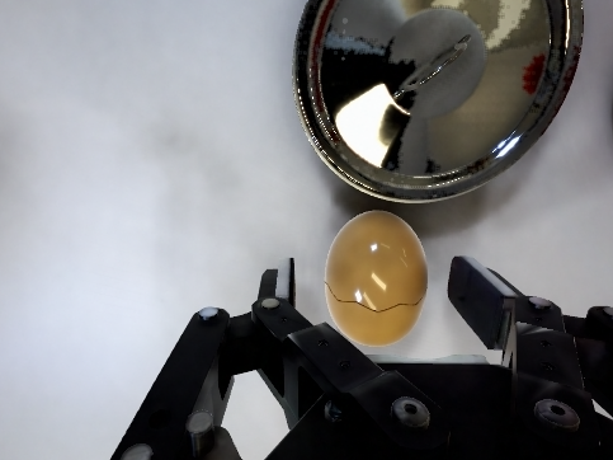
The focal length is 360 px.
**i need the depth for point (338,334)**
approximately 3.6 in

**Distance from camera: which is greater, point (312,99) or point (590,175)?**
point (590,175)

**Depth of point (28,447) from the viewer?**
approximately 8.9 in

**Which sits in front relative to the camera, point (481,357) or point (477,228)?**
point (481,357)

